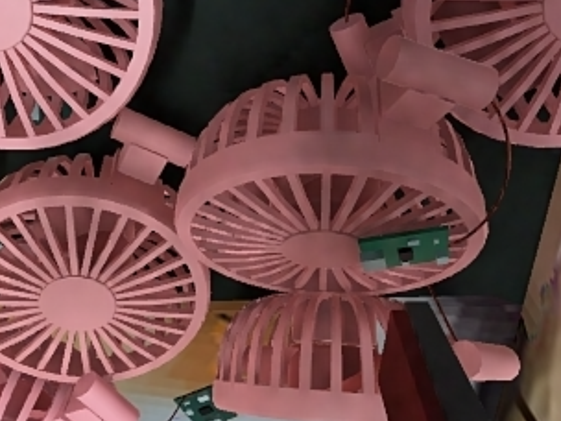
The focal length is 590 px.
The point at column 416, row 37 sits 163 millimeters from the camera.
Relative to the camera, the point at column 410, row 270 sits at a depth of 203 millimeters.
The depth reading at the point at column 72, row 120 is 175 millimeters.
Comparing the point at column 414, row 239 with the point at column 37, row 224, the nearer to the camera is the point at column 414, row 239.
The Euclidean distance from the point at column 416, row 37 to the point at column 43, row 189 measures 120 millimeters.
